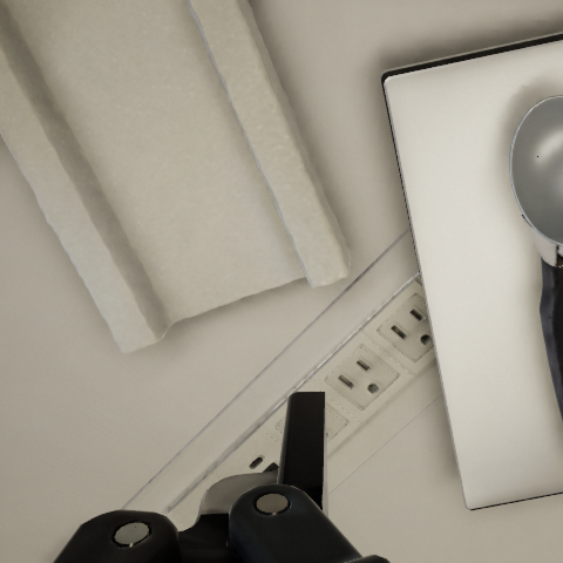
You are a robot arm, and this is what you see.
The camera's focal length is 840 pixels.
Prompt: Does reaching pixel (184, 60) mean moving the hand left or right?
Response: It's left for pixel (184, 60).

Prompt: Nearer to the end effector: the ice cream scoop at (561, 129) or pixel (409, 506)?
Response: I'd say the ice cream scoop.

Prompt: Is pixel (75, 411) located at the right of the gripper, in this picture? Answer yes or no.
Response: No

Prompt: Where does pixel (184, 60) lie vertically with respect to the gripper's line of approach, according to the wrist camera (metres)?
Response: Nudge it 0.058 m up.

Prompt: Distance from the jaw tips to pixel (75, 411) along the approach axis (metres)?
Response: 0.244 m.

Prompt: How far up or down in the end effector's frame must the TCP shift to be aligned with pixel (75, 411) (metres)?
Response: It's 0.118 m down.

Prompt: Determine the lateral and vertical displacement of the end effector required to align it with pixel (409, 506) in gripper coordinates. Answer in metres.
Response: Move 0.008 m right and 0.182 m down.

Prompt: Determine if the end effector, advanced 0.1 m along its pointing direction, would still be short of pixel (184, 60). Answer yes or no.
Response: Yes

